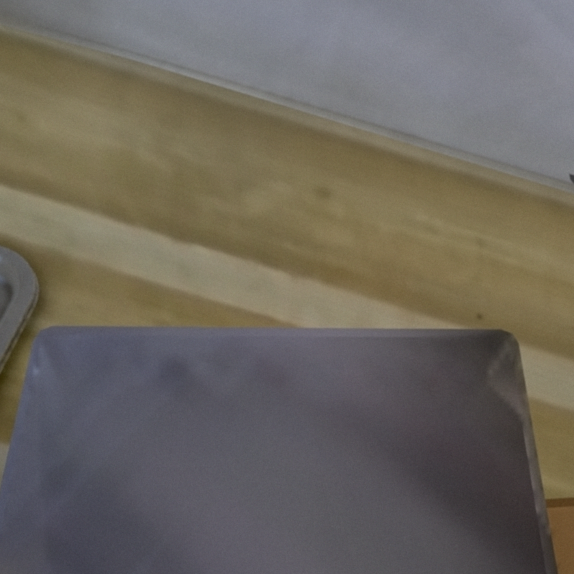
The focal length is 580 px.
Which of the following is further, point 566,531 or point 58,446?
point 566,531

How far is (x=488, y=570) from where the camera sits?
0.07 m

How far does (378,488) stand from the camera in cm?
7.6

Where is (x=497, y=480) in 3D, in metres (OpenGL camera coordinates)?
(0.028, -0.026, -0.076)

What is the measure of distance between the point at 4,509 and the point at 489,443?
6.6 centimetres

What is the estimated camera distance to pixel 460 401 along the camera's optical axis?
8.2cm

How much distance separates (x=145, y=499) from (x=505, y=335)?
57 millimetres

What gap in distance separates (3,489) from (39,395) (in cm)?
1.3

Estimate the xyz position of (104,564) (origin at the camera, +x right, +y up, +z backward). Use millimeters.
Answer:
(-23, -35, -73)

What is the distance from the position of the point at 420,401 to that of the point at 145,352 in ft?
0.13

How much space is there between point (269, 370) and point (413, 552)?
3.1 centimetres

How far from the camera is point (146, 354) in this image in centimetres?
8.6

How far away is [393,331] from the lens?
0.291ft

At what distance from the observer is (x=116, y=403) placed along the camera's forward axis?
8.3cm

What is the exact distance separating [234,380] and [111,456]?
20 mm

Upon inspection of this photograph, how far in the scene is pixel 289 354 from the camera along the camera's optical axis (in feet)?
0.28

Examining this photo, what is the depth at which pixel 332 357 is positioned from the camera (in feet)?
0.28

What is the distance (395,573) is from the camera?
0.07 m

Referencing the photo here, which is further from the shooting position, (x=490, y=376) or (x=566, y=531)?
(x=566, y=531)

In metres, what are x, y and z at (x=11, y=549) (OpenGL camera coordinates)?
(-0.035, -0.034, -0.074)
